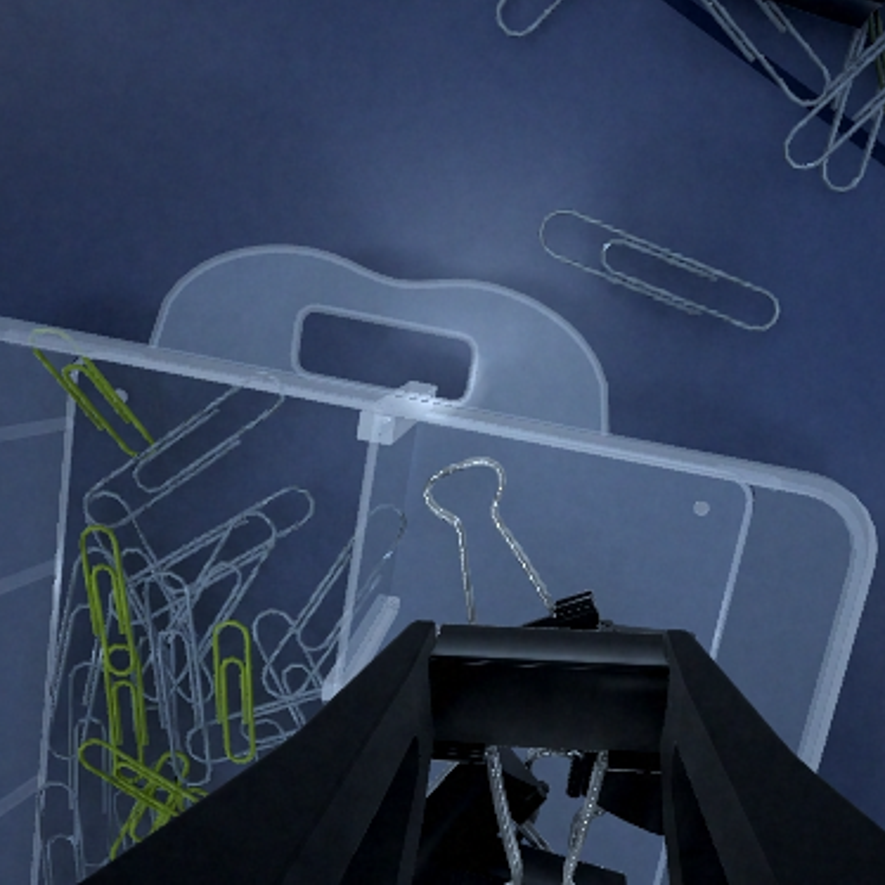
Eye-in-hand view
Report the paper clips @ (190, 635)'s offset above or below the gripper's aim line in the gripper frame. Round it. Down: 3 cm.
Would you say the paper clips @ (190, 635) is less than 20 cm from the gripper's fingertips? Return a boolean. True
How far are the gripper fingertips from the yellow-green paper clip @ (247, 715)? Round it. Approximately 8 cm.
